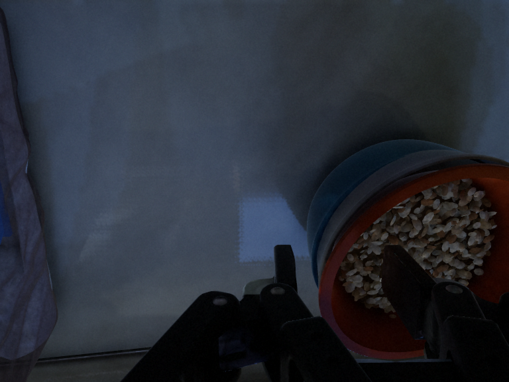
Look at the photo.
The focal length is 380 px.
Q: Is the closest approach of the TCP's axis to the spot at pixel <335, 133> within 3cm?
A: No.
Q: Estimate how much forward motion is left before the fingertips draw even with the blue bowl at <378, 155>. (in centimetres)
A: 3.8
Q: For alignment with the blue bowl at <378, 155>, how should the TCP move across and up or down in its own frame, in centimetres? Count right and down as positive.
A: (2.7, -4.2)
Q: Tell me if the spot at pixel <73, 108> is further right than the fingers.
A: No.
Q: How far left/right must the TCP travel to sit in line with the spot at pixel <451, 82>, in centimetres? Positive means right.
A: 7.5
